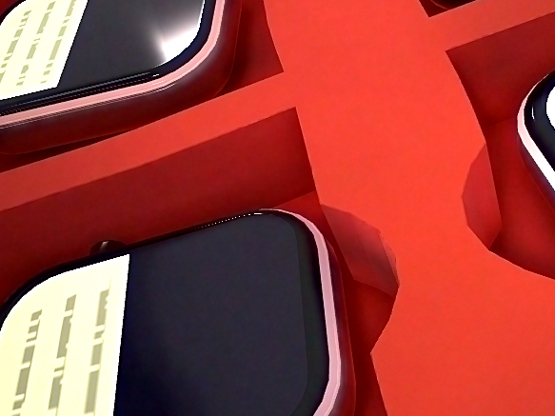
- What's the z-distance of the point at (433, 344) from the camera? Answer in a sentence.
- It's 8.7cm away.
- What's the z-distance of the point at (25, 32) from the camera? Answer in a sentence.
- It's 16.6cm away.
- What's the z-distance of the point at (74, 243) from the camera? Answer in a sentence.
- It's 13.1cm away.
